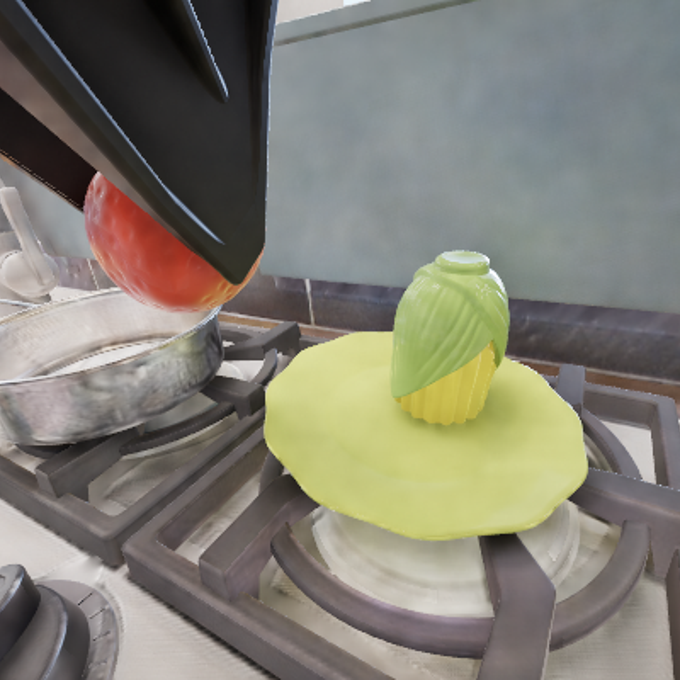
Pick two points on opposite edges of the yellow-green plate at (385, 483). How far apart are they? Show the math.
True span ≈ 9.2 cm
Edge pixels: (265, 404), (586, 476)
Apparent span = √((586 − 265)² + (476 − 404)²) = 329 px
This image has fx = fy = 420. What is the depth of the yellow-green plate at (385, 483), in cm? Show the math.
Depth = focal length × true span ÷ apparent span = 420 × 9.2 ÷ 329 = 11.7 cm
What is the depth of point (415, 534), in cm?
9.1
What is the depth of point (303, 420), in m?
0.128
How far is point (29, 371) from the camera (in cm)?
18.6
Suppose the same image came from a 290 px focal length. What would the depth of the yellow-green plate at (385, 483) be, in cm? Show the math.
Depth = focal length × true span ÷ apparent span = 290 × 9.2 ÷ 329 = 8.1 cm
